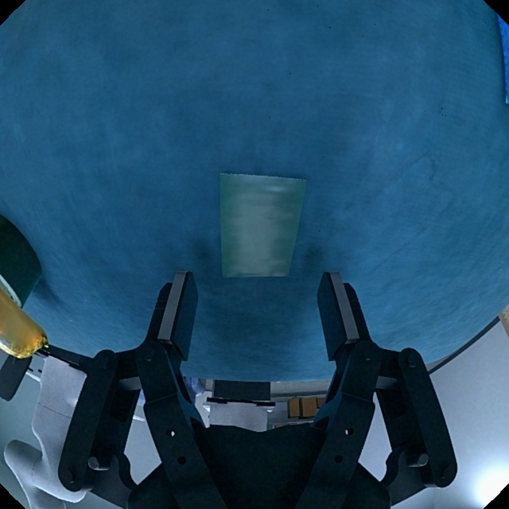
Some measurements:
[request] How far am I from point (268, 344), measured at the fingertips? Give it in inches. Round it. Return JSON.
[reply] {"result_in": 6}
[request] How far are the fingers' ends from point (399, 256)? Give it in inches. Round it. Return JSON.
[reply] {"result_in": 5}
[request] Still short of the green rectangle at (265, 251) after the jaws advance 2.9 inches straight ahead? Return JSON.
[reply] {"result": false}
